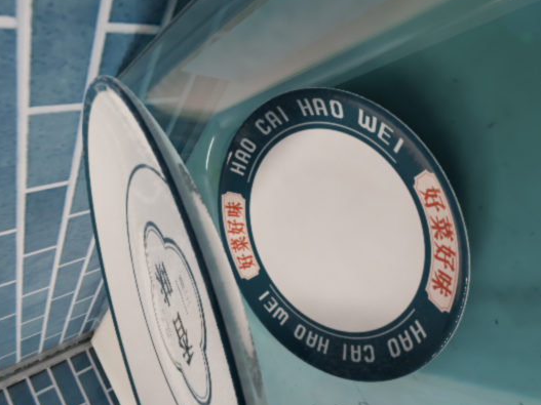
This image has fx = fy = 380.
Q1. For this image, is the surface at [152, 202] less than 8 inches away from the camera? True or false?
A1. True

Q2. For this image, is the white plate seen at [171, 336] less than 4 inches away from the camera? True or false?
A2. False

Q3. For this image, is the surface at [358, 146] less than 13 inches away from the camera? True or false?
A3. True

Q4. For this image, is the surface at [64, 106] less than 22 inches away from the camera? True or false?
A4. True

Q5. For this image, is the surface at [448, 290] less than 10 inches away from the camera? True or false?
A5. True

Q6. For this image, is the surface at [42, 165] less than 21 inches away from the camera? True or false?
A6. True

